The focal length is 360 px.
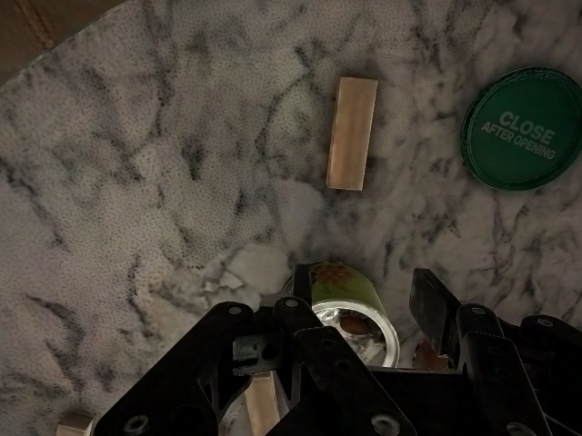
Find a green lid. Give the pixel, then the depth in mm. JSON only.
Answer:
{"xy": [520, 129], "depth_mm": 257}

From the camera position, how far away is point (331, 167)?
0.254 meters

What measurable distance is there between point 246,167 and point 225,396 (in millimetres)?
185

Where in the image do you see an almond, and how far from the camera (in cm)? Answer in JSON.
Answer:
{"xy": [358, 326], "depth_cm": 25.9}

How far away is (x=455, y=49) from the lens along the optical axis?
246mm

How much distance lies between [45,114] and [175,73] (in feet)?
0.331

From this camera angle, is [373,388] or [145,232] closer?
[373,388]

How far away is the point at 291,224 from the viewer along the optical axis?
11.16 inches

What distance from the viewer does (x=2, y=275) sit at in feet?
0.974

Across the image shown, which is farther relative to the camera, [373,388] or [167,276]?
[167,276]

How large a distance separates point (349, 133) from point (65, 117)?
8.00 inches

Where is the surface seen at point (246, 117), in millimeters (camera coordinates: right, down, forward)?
(-32, -72, 259)

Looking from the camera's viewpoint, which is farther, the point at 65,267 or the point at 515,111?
the point at 65,267

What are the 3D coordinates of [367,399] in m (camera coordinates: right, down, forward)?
(0.016, 0.037, 0.074)

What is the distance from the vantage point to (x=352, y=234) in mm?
286

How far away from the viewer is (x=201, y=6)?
9.37 inches

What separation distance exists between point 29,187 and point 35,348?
148mm

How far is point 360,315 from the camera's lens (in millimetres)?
266

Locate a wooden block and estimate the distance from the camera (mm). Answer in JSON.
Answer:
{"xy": [360, 109], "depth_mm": 243}

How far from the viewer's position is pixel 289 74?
0.821ft
